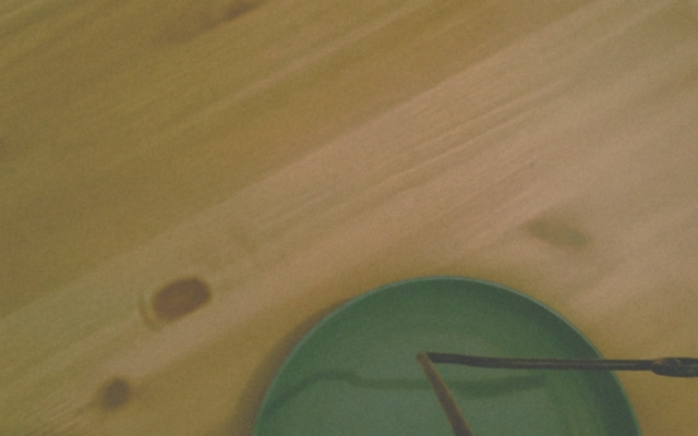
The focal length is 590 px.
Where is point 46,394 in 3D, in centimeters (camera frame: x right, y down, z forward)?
(-16.0, 9.3, 31.4)

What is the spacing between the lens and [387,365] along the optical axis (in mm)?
315

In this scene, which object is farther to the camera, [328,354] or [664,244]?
[664,244]

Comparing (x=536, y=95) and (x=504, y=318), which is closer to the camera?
(x=504, y=318)

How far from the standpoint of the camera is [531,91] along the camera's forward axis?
34.5cm

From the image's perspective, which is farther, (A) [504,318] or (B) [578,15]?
(B) [578,15]

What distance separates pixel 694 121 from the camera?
1.131 ft

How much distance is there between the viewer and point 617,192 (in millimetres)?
337

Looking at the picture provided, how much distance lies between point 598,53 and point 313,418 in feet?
0.866

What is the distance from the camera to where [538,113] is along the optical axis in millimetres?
343

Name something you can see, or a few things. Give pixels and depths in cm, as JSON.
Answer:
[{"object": "black wire rack", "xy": [435, 380], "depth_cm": 19.2}]

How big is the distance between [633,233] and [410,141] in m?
0.136

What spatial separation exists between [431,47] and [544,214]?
0.384 ft

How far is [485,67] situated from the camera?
347 mm

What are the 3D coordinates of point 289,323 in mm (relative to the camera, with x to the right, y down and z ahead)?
(-32, 57, 322)

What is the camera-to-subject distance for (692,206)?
0.337 meters

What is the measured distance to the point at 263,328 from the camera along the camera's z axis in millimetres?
321

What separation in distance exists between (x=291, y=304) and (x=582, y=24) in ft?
0.778
